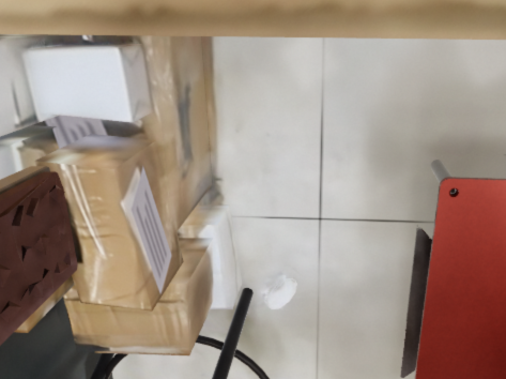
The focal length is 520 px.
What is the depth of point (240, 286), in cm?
104.6
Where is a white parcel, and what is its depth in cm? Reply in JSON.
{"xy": [210, 223], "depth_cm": 90.8}
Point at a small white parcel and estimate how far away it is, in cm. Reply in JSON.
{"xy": [73, 76], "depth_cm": 58.8}
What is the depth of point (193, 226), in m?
0.904
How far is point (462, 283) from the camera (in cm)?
74.8
